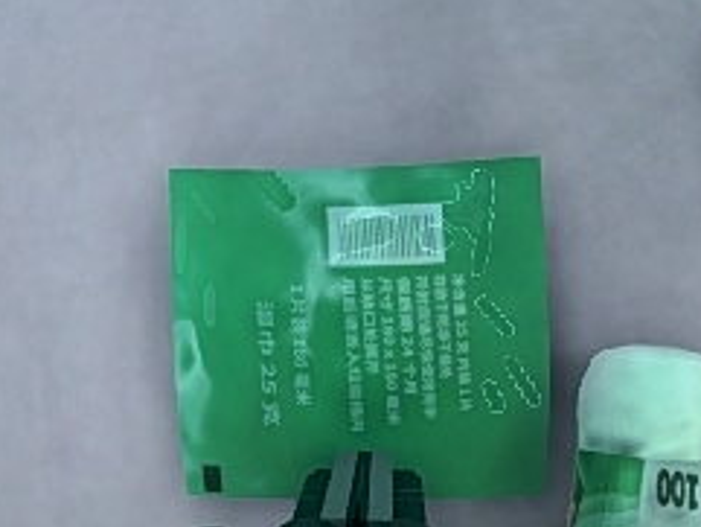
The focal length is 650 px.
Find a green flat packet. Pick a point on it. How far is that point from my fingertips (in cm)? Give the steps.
Where the fingertips would meet: at (365, 496), depth ≈ 15.5 cm
Green flat packet: at (437, 374), depth ≈ 16.0 cm
Ahead = object depth - fingertip depth = 16.0 - 15.5 = 0.5 cm
Right of the fingertips ≈ 1.8 cm
Down from the fingertips ≈ -3.0 cm
Total distance = sqrt(ahead^2 + right^2 + down^2) = sqrt(0.5^2 + 1.8^2 + (-3.0)^2) = 3.5 cm
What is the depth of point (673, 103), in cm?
18.8
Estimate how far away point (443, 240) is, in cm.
15.6
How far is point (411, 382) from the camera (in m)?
0.16
